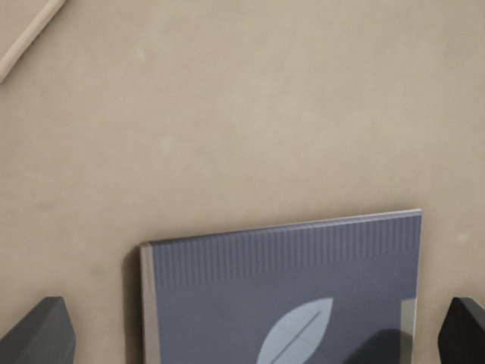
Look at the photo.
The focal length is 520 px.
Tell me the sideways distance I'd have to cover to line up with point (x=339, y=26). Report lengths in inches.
right by 0.6 in
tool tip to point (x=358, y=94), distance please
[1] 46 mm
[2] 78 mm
[1]
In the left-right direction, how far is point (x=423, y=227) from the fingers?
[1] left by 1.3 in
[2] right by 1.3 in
[2]
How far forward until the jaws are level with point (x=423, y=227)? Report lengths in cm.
1.4 cm
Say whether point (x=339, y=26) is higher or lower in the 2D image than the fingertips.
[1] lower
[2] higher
[2]
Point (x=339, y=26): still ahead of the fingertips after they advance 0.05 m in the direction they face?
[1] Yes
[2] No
[2]
